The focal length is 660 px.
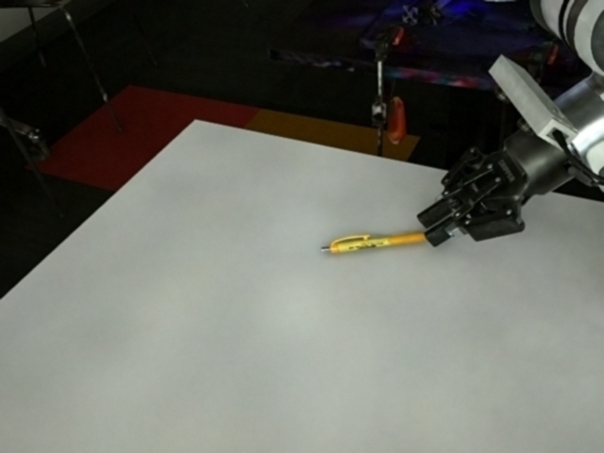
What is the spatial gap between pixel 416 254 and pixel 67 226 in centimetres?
152.3

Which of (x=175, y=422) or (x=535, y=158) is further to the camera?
(x=535, y=158)

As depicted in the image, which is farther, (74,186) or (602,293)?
(74,186)

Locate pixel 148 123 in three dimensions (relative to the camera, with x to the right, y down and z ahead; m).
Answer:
(-0.567, -0.382, 2.456)

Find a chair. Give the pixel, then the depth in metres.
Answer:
(8, 3), 2.198 metres

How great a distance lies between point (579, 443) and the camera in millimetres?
569

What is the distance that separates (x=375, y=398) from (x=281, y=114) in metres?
1.903

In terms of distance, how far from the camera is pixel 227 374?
0.653 metres

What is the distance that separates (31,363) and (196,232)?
24.3 cm

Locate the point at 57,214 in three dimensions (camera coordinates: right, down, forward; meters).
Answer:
(-0.765, -0.037, 2.074)

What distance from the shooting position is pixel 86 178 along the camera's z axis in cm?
221.1

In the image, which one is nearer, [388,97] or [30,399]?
[30,399]

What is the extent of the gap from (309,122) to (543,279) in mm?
1729

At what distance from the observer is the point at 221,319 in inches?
27.89

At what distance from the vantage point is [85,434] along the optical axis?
0.613 metres

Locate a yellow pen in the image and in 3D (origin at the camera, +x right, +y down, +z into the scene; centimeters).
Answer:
[351,245], at (5.7, 2.2, 76.7)

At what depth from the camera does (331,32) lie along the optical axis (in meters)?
1.032

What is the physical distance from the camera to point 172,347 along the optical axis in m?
0.684

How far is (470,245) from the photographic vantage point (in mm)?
766
